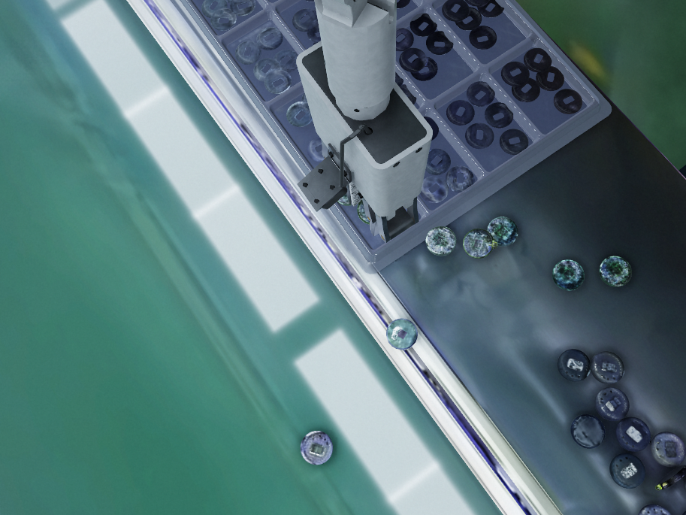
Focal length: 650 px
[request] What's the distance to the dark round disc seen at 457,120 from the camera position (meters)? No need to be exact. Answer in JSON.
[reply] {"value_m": 0.64}
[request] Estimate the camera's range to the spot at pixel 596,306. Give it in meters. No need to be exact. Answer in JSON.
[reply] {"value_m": 0.59}
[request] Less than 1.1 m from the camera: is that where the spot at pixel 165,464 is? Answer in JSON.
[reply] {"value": true}
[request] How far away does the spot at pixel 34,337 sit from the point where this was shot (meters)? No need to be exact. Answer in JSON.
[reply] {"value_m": 0.62}
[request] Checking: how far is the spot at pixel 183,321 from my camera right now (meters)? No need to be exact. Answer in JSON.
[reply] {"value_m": 0.61}
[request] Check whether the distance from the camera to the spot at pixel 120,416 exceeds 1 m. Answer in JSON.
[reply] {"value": false}
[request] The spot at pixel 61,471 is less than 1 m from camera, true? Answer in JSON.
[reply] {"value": true}
